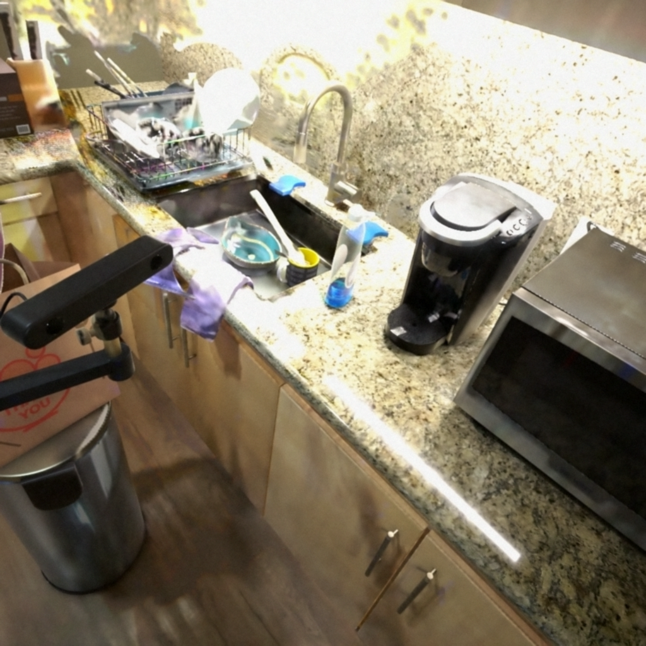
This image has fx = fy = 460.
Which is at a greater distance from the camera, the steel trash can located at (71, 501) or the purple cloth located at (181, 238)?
The purple cloth

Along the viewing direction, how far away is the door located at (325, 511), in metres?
About 1.081 metres

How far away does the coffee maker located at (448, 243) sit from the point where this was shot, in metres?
About 0.796 metres

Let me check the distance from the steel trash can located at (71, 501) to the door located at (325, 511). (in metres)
About 0.549 metres

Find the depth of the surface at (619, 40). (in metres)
About 0.563 metres

